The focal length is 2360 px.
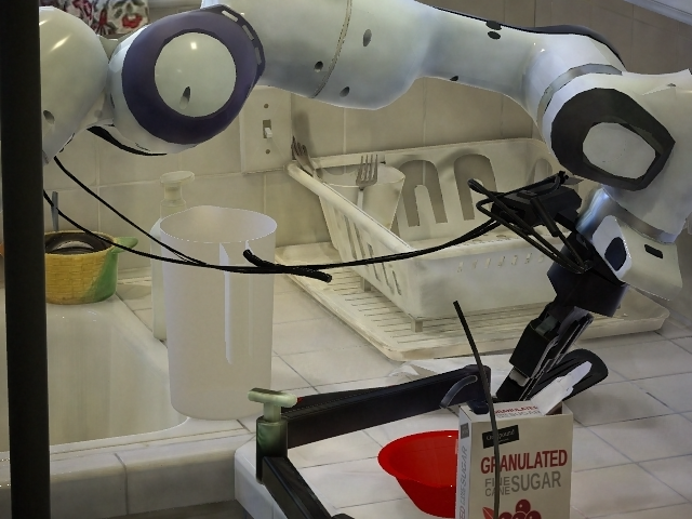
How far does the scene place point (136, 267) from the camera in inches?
118.58

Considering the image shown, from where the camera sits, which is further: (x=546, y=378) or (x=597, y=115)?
(x=546, y=378)

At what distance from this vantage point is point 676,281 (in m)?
2.119

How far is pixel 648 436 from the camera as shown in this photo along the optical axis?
2467 mm

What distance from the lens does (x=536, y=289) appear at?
9.141 ft

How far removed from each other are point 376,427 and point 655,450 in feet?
0.963

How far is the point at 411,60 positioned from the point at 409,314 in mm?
775

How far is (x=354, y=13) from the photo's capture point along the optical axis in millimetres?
1999

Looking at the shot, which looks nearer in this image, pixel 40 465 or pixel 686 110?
pixel 40 465

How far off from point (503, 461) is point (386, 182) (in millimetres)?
1052

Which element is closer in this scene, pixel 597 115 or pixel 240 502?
pixel 597 115

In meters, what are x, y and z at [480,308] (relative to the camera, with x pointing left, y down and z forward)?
(-0.159, 0.058, 2.780)

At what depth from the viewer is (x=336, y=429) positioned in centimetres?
188.2

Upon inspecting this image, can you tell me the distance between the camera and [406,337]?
276.0cm

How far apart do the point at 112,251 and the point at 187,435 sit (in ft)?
1.521

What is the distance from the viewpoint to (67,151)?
2.937m

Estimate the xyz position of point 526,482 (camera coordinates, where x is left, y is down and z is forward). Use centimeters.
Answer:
(-15.8, 19.6, 206.7)
